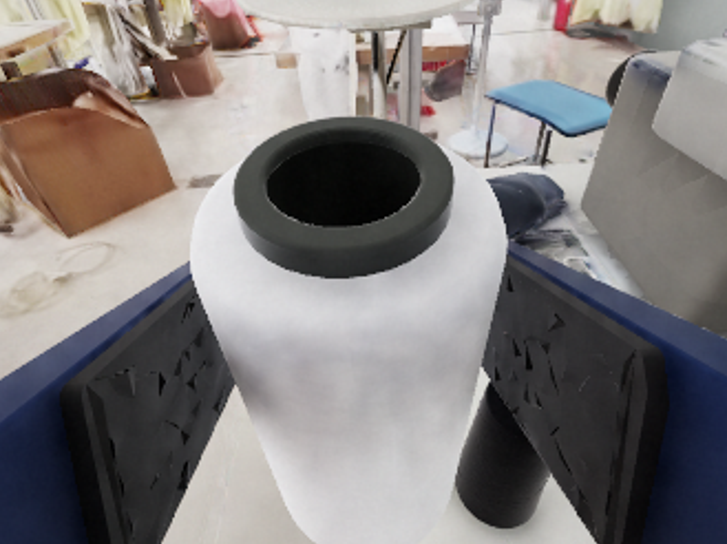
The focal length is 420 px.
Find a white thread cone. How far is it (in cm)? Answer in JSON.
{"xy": [292, 266], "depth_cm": 4.7}
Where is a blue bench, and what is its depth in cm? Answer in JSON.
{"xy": [553, 96], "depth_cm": 172.9}
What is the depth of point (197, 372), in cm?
6.5
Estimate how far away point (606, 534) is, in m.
0.044
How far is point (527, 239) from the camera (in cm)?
47.6
